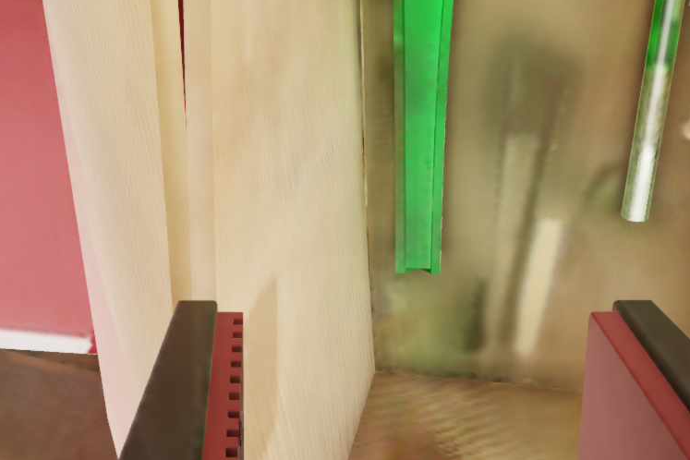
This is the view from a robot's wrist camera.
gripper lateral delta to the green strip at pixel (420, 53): right 1.8 centimetres
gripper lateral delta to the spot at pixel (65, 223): left 7.0 centimetres
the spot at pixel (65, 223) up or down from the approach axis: down
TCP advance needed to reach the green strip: 16.1 centimetres
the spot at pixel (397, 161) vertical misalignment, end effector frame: down 1.2 centimetres
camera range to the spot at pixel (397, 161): 31.4 centimetres
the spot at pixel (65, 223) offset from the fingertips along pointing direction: 19.4 centimetres
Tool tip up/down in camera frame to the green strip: up
